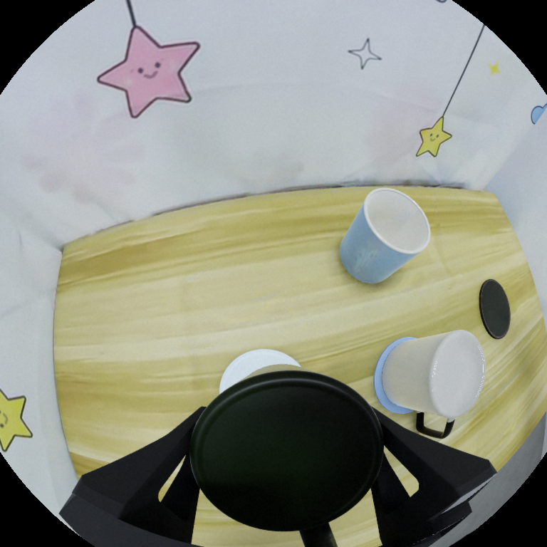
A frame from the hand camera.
Kindly provide the distance between the black mug at (266, 450) and the blue mug at (376, 237). Use a full sentence. The 3D distance between the black mug at (266, 450) and the blue mug at (376, 237) comes to 18.7 cm.
How far is pixel (317, 69) from where the picture was taken? Tell me briefly. Pixel (317, 69) has a depth from the camera of 15.7 cm.
In terms of distance to the camera, which is greater: the blue round coaster at (387, 402) or the black mug at (266, 450)? Use a full sentence. For the blue round coaster at (387, 402) versus the black mug at (266, 450), the deeper object is the blue round coaster.
Determine whether the black round coaster at (498, 325) or the blue mug at (376, 237) is closer to the camera. Use a full sentence. Looking at the black round coaster at (498, 325) and the blue mug at (376, 237), the camera sits closer to the blue mug.
What's the camera's distance to the white mug at (407, 374)? Use a full sentence. The distance between the lens and the white mug at (407, 374) is 17.6 cm.
Let me know whether pixel (308, 397) is farther from the camera than 10 cm. Yes or no? no
How much distance separates the camera from pixel (377, 253)? Tell me briefly. Looking through the camera, pixel (377, 253) is about 20.5 cm away.
